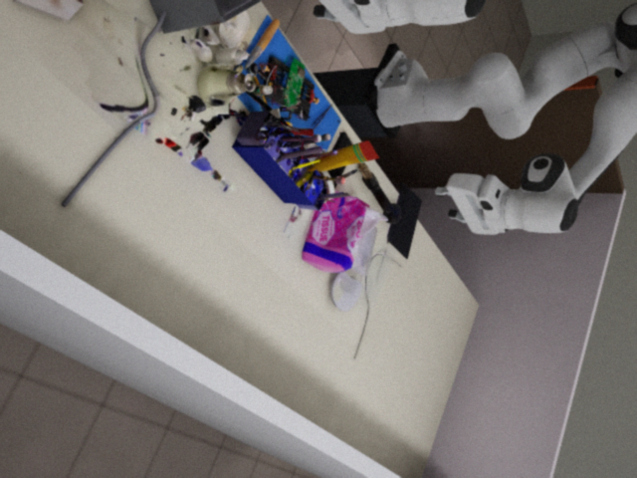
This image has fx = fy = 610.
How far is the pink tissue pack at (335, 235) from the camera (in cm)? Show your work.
True span ≈ 20.5 cm
Endpoints: (313, 265), (362, 201)
Span in the image = √((362 - 313)² + (265 - 201)²) = 81 px
Distance = focal length · true span / span in the image = 610 · 20.5 / 81 = 154.4 cm
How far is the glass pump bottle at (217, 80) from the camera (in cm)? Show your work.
True span ≈ 7.9 cm
Endpoints: (214, 64), (222, 105)
Span in the image = √((222 - 214)² + (105 - 64)²) = 42 px
Distance = focal length · true span / span in the image = 610 · 7.9 / 42 = 114.7 cm
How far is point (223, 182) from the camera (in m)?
1.299
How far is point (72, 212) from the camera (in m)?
1.037
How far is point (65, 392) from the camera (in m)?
1.945
